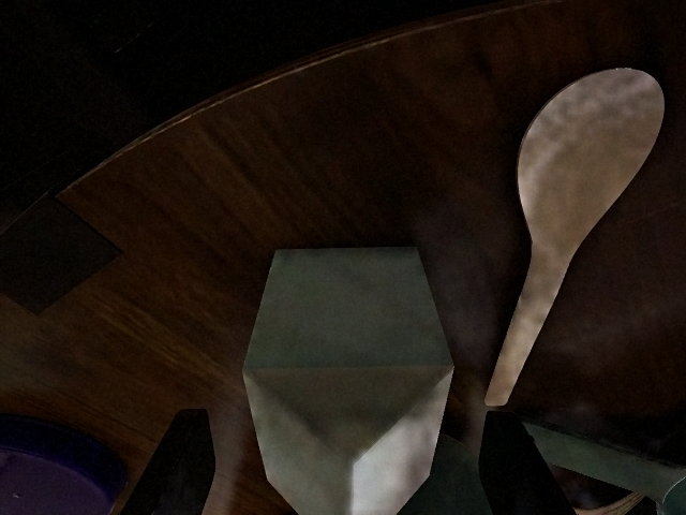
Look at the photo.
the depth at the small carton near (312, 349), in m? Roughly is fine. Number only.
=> 0.10
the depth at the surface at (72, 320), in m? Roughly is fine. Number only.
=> 0.16
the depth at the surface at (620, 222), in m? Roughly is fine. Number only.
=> 0.13
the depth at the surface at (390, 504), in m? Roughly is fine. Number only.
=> 0.10
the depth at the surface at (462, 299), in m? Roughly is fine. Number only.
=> 0.15
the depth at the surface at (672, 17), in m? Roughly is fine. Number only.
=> 0.10
